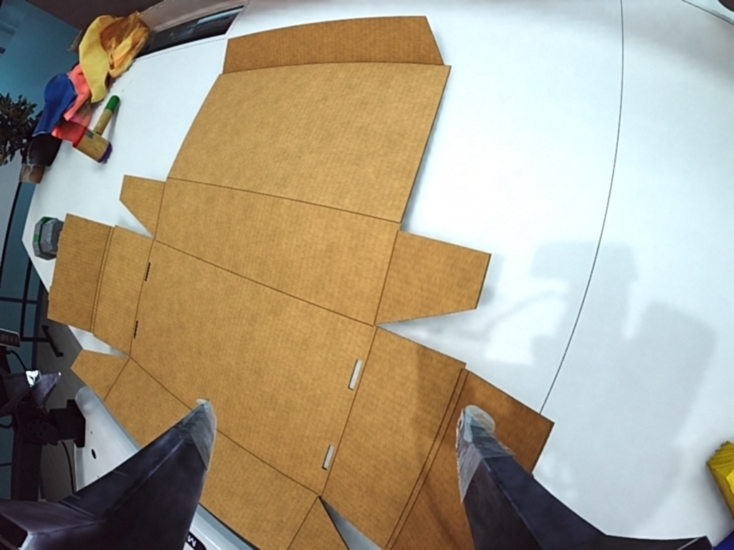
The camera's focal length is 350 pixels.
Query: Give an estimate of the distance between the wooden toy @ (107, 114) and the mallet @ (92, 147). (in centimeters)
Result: 8.8 centimetres
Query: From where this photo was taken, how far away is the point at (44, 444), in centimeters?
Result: 35.7 centimetres
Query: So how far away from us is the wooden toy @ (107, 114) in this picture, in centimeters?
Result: 47.9 centimetres
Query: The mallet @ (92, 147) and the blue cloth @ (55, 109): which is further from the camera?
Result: the blue cloth
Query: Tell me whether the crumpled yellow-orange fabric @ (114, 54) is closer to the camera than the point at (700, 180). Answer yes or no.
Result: no
